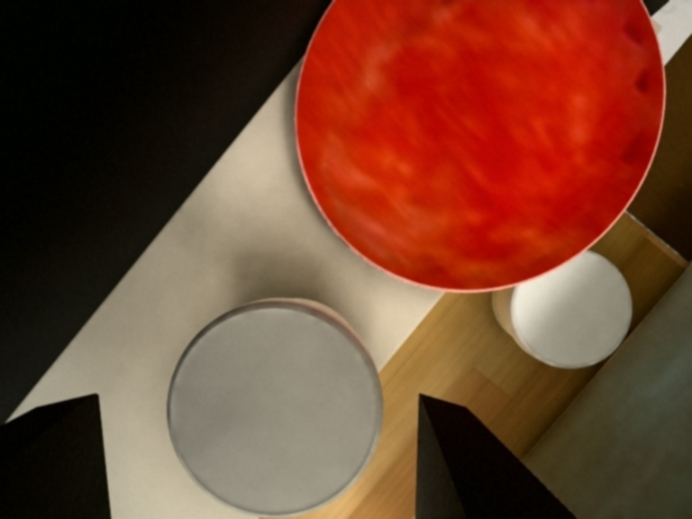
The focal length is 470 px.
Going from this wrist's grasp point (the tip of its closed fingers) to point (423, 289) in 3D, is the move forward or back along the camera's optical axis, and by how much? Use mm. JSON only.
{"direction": "forward", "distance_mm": 51}

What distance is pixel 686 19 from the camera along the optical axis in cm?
26.6

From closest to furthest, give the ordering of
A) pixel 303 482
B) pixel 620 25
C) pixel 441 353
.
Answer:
pixel 303 482, pixel 620 25, pixel 441 353

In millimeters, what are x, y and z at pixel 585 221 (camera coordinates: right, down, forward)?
(63, -10, 124)

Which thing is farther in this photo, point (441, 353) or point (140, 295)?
point (441, 353)

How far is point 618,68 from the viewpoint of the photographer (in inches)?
4.93

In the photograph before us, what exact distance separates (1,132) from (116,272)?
0.072 metres

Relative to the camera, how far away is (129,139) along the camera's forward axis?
90mm

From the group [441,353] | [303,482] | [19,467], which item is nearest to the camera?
[19,467]

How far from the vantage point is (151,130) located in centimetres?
9.4

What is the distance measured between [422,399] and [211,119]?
0.081 metres

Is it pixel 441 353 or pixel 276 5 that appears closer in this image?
pixel 276 5

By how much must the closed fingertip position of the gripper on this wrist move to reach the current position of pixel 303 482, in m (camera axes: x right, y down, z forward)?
(0.006, 0.011, 0.013)

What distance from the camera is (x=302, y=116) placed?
0.399 feet

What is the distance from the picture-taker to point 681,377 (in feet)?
0.664

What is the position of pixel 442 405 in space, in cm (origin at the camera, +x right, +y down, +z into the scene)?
(1.5, 2.3, 7.5)

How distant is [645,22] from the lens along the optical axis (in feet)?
0.395

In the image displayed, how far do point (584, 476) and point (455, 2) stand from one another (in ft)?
0.661

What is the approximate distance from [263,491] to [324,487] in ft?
0.041

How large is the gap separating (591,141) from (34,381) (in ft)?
0.558

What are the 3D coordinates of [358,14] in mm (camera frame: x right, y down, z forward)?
(3, -65, 124)

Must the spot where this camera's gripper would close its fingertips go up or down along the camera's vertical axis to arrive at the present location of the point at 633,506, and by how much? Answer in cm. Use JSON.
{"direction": "down", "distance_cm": 5.6}

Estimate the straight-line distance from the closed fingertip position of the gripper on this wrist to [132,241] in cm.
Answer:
7.1

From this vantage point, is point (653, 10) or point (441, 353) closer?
point (653, 10)

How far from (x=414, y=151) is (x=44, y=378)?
0.407 feet

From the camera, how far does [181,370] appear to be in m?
0.096

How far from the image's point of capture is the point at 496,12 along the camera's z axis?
0.425 ft
